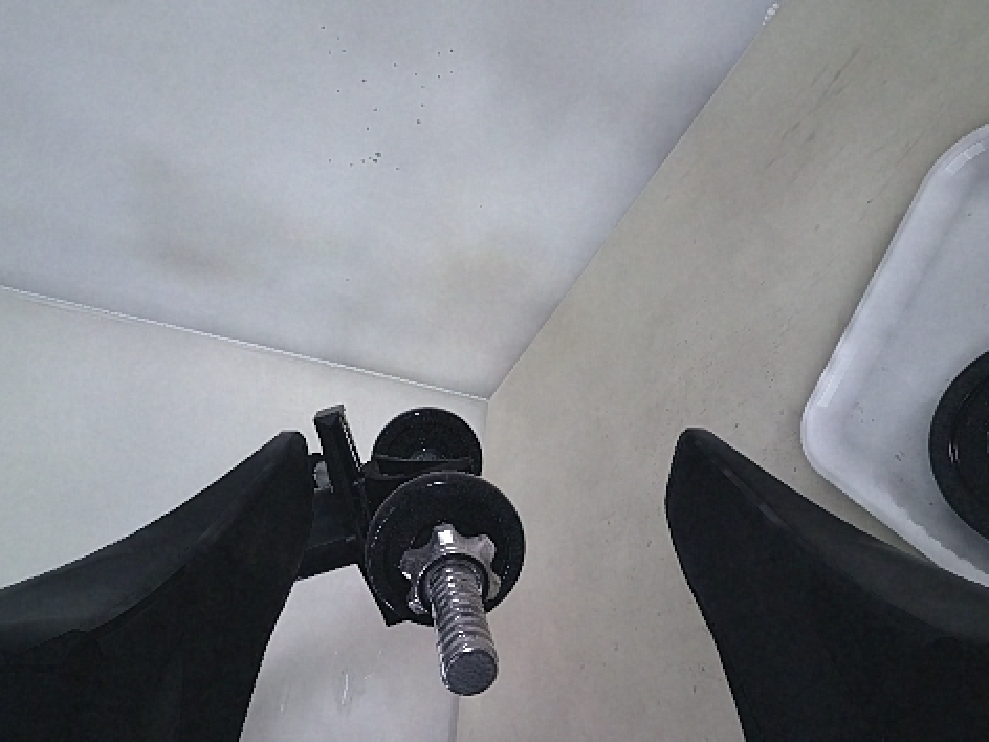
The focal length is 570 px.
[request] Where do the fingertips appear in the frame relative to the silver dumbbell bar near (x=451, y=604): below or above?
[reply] The fingertips appear above the silver dumbbell bar near (x=451, y=604) in the frame.
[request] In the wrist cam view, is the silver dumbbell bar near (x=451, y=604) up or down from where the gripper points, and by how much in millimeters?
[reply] Should be 133 mm down.
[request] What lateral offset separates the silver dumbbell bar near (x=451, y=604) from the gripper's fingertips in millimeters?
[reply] It's 13 mm left.
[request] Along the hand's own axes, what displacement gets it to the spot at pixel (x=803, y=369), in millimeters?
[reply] The hand-frame displacement from the fingertips to the spot at pixel (x=803, y=369) is 213 mm right, 88 mm down and 245 mm forward.
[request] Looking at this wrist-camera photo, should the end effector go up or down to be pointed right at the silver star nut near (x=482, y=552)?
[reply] Go down to aim at the silver star nut near (x=482, y=552).
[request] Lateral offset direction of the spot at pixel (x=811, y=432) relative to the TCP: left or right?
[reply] I'd say right.
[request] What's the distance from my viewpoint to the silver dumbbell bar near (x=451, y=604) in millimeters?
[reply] Roughly 256 mm.
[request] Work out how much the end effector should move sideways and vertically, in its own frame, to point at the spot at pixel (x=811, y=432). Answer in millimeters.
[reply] The alignment correction needed for the spot at pixel (x=811, y=432) in the tool frame is 199 mm right and 107 mm down.
